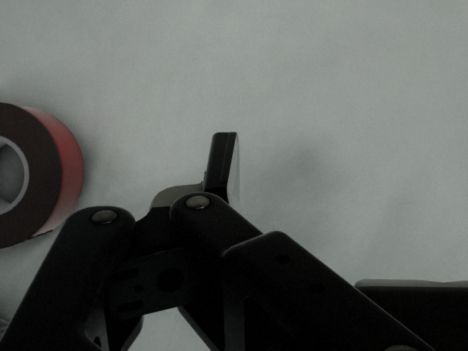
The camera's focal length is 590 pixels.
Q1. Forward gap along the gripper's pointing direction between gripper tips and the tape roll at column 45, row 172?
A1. 2.0 centimetres

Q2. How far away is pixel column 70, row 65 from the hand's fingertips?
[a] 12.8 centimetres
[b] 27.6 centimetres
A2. [a]

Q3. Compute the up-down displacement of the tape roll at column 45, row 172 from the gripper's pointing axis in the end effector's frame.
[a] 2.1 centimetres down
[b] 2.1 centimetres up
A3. [a]

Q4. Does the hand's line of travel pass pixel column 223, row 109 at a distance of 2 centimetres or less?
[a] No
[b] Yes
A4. [a]

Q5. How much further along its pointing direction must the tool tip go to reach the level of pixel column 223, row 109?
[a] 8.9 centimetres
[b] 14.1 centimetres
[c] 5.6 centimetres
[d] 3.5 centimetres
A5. [c]

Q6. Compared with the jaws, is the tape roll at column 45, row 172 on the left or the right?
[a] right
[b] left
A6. [b]

